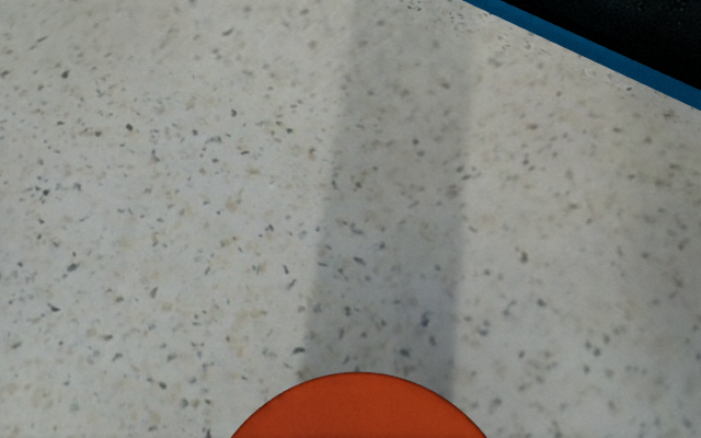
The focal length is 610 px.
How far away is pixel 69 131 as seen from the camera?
0.846ft

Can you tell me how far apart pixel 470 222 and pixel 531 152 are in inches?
1.69

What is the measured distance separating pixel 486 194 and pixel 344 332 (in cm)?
8.0

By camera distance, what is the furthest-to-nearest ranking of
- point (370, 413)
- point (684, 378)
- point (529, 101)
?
point (529, 101), point (684, 378), point (370, 413)

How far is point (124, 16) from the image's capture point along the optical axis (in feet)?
0.95

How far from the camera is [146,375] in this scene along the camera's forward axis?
0.688 ft

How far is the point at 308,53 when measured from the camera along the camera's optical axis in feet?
0.91

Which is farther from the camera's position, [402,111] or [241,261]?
[402,111]

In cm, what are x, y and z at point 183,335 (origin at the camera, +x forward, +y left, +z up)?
(21.6, 5.9, -4.1)

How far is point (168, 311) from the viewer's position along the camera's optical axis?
0.22 meters

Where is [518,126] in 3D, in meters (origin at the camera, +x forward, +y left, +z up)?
(0.257, -0.071, 0.039)

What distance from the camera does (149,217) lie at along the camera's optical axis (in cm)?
23.8

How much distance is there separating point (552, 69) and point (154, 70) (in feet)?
0.58

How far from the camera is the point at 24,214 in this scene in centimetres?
24.0

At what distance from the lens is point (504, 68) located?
10.69 inches

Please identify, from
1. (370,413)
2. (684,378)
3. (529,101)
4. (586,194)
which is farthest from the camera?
(529,101)

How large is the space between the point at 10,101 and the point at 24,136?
0.02 metres

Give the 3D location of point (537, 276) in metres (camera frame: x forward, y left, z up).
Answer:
(0.225, -0.069, -0.021)

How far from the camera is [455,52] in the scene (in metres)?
0.28

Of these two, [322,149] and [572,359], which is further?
[322,149]

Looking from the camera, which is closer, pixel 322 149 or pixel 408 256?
pixel 408 256

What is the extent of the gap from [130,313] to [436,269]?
113mm

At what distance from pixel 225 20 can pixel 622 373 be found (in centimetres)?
22.6
